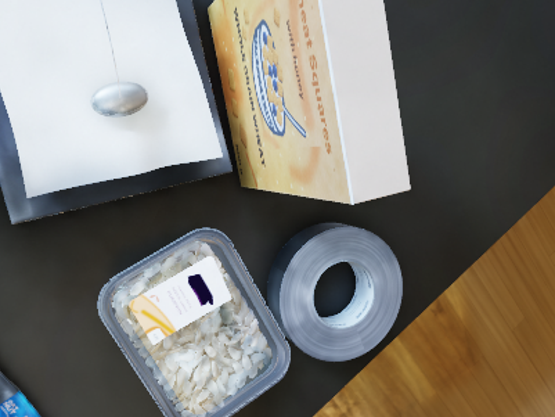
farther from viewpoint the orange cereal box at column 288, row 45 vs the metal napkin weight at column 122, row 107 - the metal napkin weight
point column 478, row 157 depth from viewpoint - 29.1 inches
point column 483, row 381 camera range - 66.4 inches
